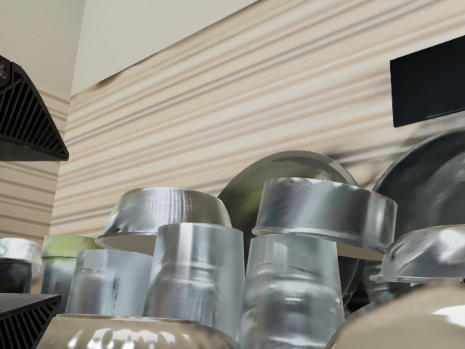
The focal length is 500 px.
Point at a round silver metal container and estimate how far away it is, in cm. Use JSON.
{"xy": [356, 219], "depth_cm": 45.6}
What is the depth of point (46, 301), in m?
0.173
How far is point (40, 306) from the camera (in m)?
0.168
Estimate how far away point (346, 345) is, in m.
0.133
